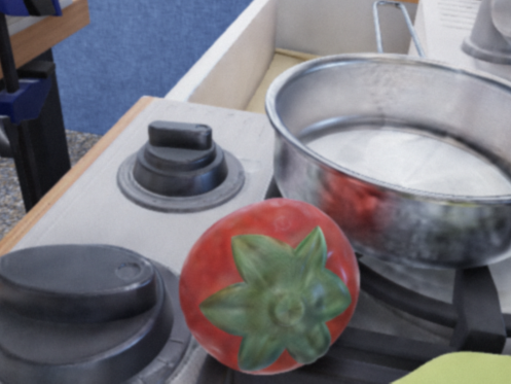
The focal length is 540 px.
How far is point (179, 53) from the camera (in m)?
1.093
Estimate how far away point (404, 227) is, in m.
0.139
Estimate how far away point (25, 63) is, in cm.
38.1
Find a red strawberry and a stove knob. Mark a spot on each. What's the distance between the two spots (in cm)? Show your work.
Red strawberry: at (257, 266), depth ~ 11.2 cm
Stove knob: at (85, 288), depth ~ 13.0 cm
Offset across the image ~ 4.3 cm
Depth offset = 13.0 - 11.2 = 1.8 cm
Straight-line distance = sqrt(offset across the image**2 + depth offset**2) = sqrt(4.3**2 + 1.8**2) = 4.7 cm
